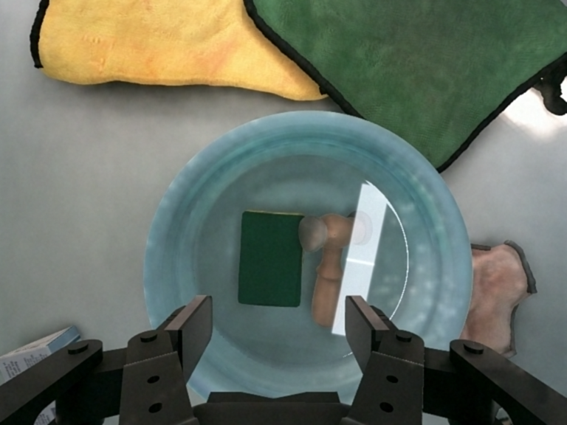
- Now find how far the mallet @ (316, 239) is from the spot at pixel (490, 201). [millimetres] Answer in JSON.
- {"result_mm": 220}
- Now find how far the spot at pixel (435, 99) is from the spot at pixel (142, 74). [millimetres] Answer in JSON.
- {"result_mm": 306}
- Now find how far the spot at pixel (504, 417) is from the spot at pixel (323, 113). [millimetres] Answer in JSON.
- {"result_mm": 370}
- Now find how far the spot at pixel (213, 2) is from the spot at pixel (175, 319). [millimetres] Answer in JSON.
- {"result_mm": 304}
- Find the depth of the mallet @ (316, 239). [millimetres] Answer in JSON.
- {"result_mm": 236}
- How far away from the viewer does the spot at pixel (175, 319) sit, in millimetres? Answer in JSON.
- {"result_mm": 100}
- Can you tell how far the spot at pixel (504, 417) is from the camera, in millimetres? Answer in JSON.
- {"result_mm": 277}
